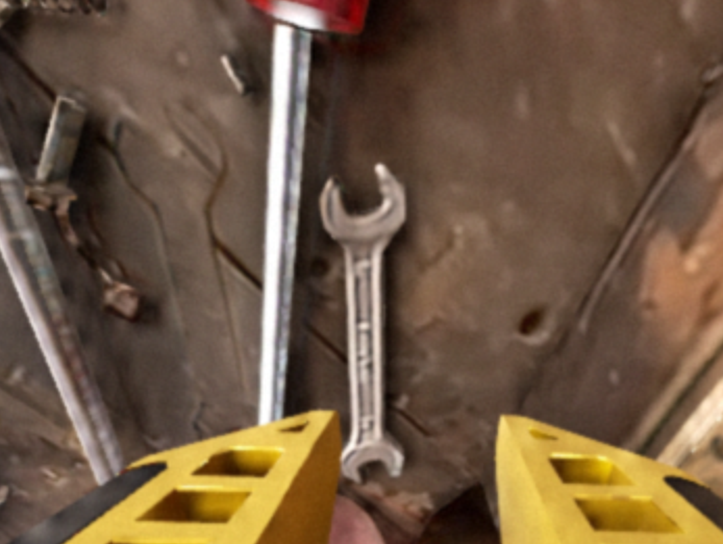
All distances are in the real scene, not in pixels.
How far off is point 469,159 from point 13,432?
0.172 m

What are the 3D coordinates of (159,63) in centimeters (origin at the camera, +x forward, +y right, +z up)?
(11.0, -4.5, 4.7)

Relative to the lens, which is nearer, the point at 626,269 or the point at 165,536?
the point at 165,536

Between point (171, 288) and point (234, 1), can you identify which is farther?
point (171, 288)

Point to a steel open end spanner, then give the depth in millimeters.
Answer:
(378, 230), 111 millimeters

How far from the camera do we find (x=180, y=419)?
14.3 cm

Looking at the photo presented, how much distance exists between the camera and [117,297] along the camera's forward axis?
0.409ft

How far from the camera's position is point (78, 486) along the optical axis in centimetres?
15.7

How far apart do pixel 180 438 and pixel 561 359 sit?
130 millimetres

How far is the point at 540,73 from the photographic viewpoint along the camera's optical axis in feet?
0.323

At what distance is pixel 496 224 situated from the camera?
0.361 feet

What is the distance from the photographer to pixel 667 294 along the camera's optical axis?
0.272 feet

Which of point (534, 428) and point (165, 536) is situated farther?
point (534, 428)

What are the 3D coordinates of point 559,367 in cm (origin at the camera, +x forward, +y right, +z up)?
(11.3, 6.1, -3.0)

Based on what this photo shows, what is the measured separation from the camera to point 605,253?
108 millimetres

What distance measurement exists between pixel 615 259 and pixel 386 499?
117 millimetres

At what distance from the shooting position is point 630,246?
100mm

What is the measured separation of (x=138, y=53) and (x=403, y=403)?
0.380 ft
